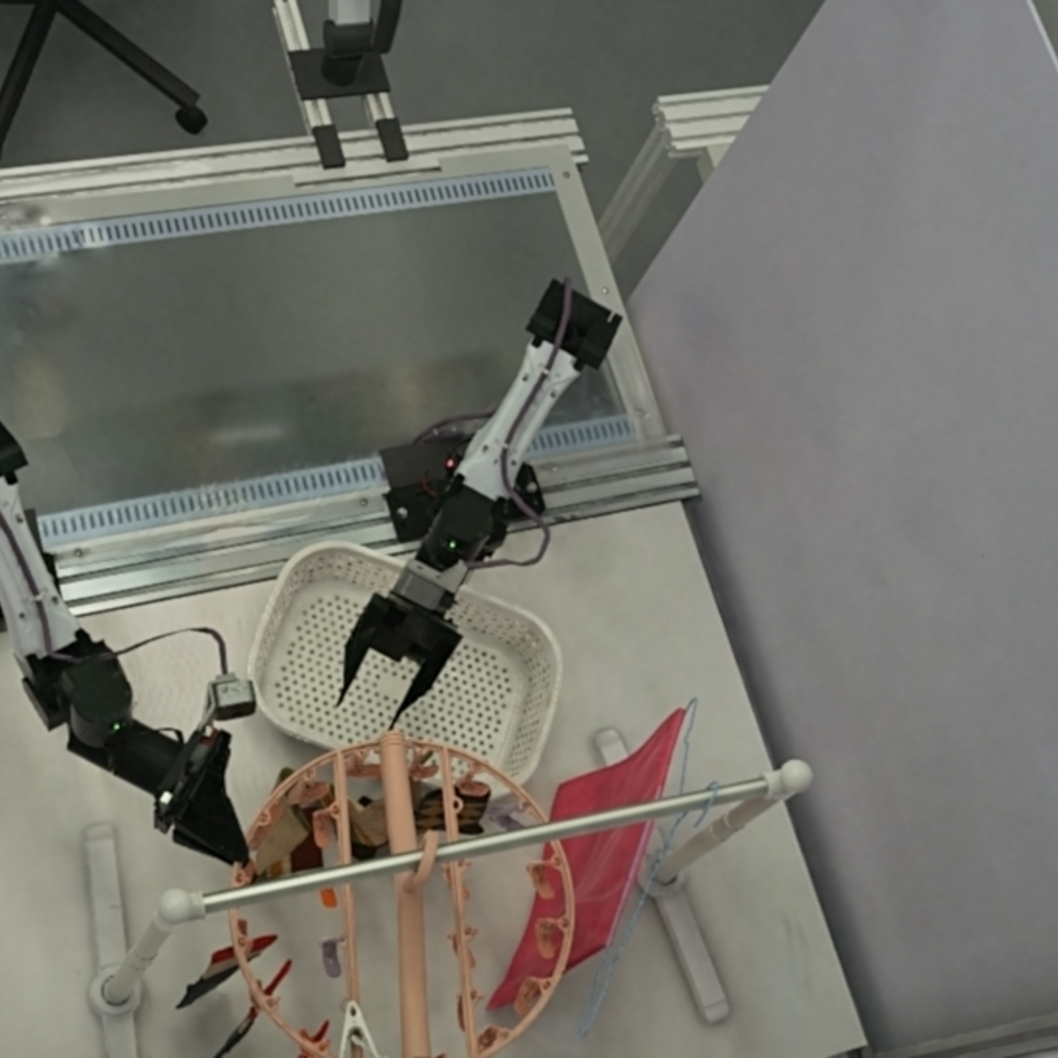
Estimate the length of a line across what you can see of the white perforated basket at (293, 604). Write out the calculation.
True size: about 24.4 cm
Edge pixels: (303, 739), (374, 550)
Size in pixels = sqrt((374 - 303)^2 + (739 - 550)^2) = 202 px
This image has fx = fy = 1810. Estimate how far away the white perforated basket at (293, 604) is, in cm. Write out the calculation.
Depth = focal length * true size / size in pixels = 1810 * 24.4 / 202 = 218.6 cm
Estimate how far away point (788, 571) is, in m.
2.207
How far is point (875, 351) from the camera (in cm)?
194.2
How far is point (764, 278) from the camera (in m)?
2.149
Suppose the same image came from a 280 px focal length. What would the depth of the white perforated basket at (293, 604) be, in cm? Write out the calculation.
Depth = focal length * true size / size in pixels = 280 * 24.4 / 202 = 33.8 cm
